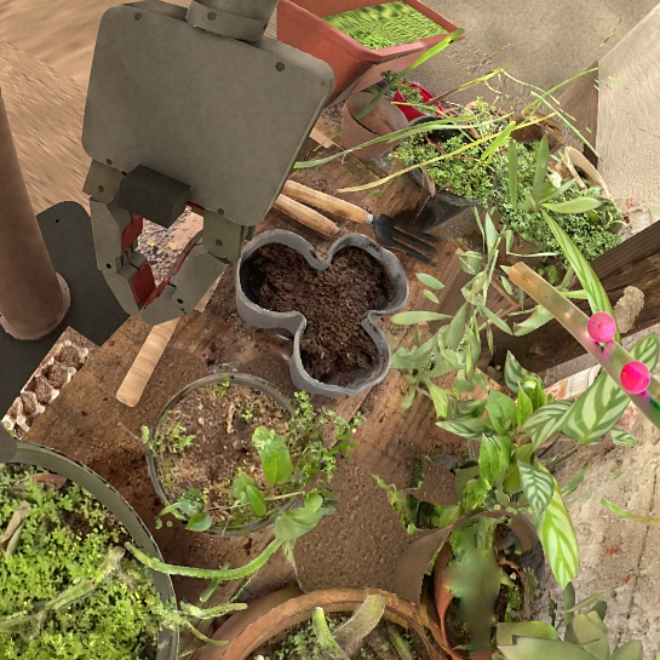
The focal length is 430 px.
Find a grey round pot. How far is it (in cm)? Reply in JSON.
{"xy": [242, 486], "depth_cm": 28.0}
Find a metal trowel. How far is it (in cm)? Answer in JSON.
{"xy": [141, 362], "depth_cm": 41.3}
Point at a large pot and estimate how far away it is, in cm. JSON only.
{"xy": [22, 535], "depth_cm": 27.1}
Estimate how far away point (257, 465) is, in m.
0.35
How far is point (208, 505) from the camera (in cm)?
32.5
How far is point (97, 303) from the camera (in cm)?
92.6
